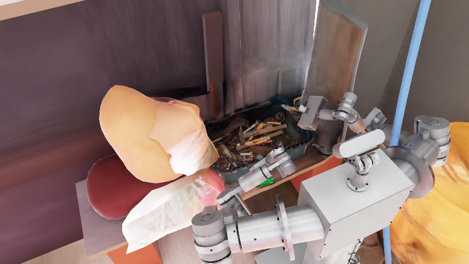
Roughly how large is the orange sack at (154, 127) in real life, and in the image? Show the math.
Actual size ≈ 46.8 cm
Edges: (136, 89), (178, 176)
Size in the image = √((178 − 136)² + (176 − 89)²) = 97 px
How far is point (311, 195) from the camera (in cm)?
110.2
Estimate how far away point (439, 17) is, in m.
2.047
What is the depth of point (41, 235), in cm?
229.6
